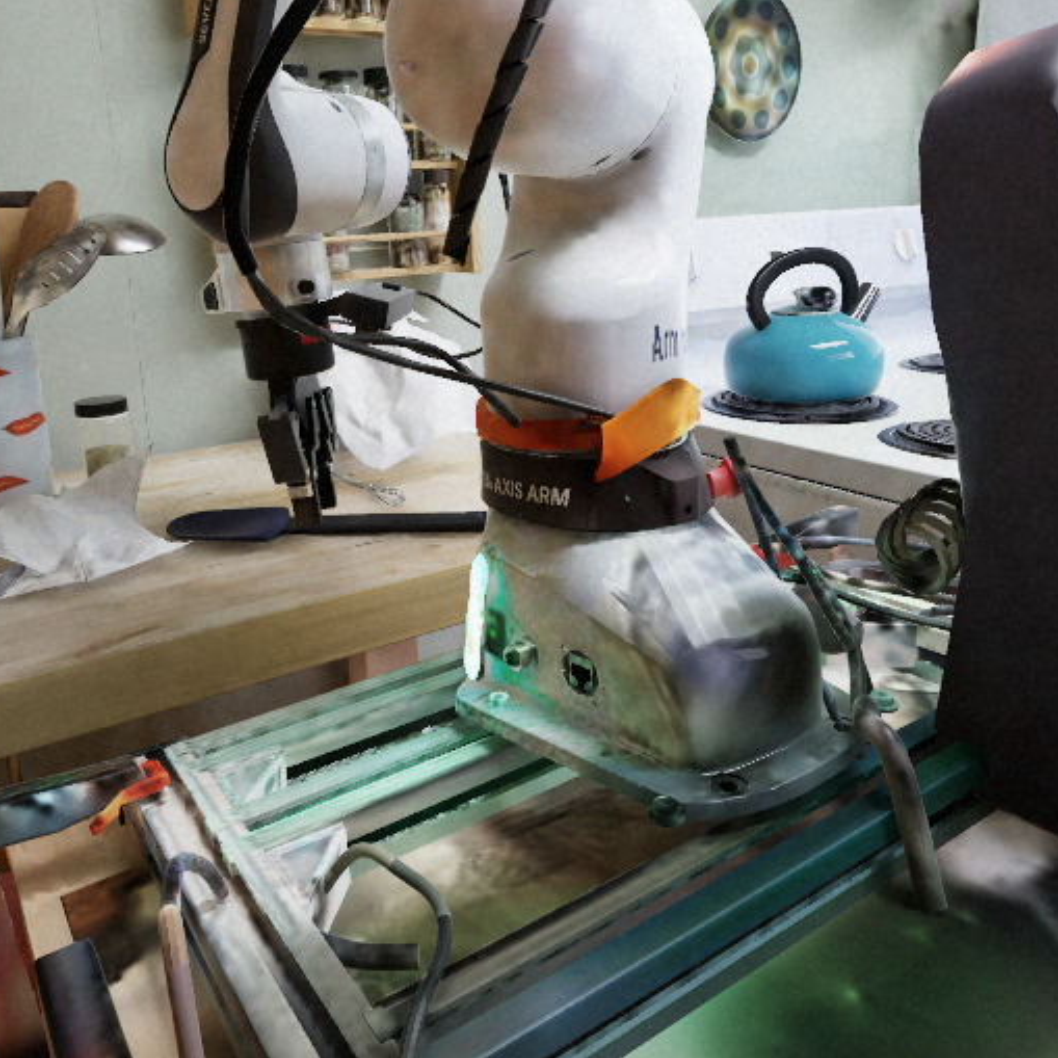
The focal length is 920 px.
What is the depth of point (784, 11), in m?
1.466
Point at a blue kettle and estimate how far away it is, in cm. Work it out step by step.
Pixel: (805, 348)
Edge pixels: (804, 247), (804, 402)
Apparent span = 402 − 247 = 155 px
Real span ≈ 20.4 cm
Distance from the camera = focal length × real span ÷ apparent span = 920 × 20.4 ÷ 155 = 121.1 cm
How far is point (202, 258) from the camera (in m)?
1.102
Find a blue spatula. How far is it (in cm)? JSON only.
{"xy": [225, 526], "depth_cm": 80.8}
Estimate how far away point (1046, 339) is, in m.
0.399
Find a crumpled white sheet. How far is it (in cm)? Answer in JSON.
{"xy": [19, 529], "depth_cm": 71.8}
